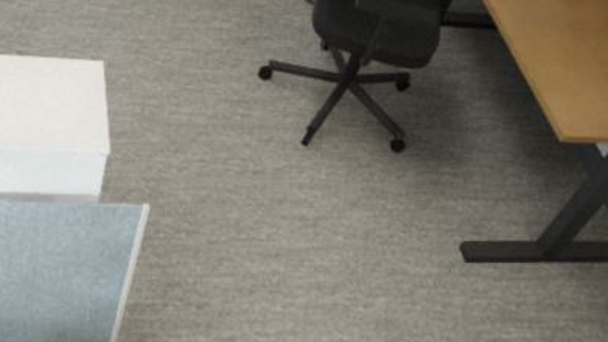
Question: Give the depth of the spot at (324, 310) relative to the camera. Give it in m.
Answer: roughly 2.82m

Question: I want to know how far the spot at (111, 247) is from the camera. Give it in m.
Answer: roughly 1.97m

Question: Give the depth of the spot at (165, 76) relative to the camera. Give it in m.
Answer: roughly 3.32m

